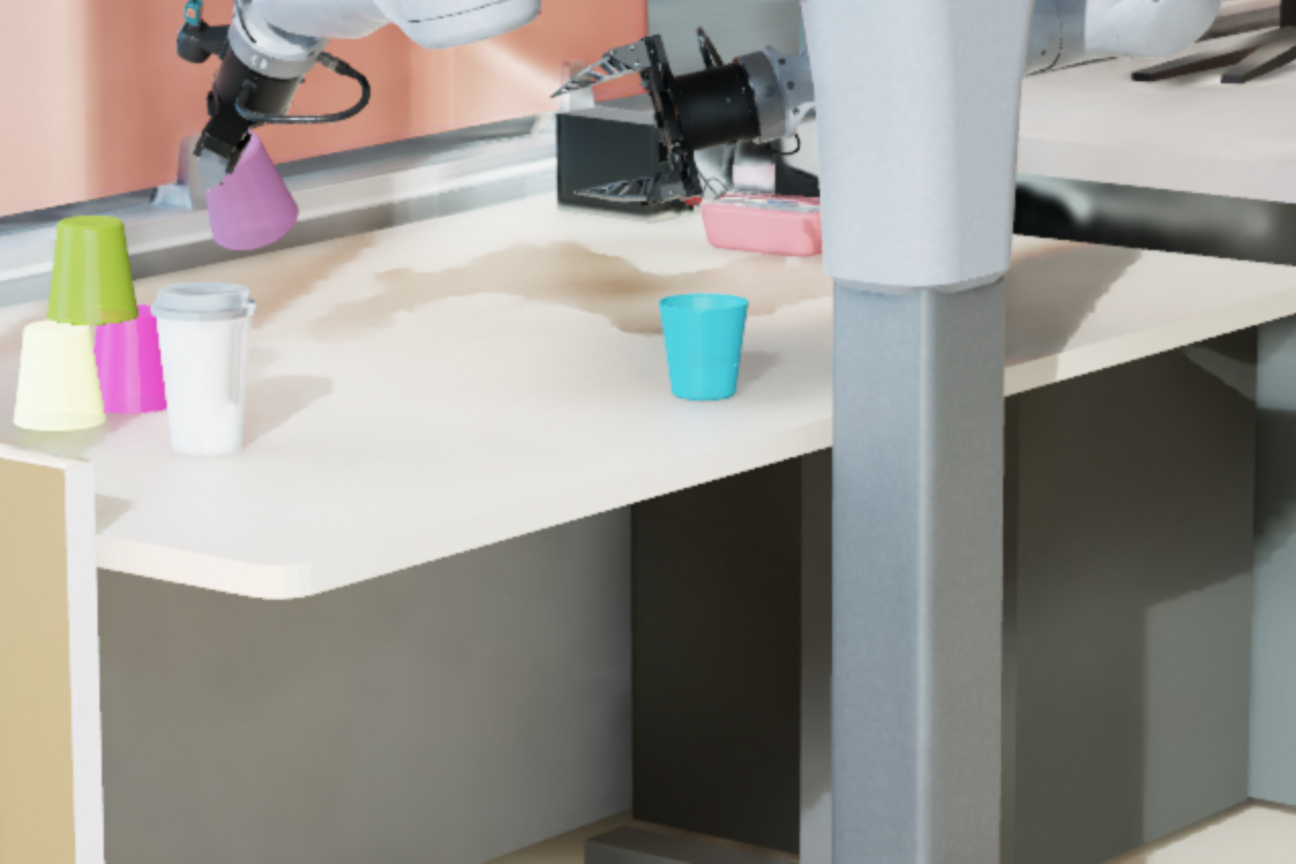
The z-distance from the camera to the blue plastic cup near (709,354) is 4.11 m.
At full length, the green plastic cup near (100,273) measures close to 0.10 m.
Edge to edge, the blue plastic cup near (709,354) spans 0.07 m.
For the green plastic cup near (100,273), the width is 0.06 m.
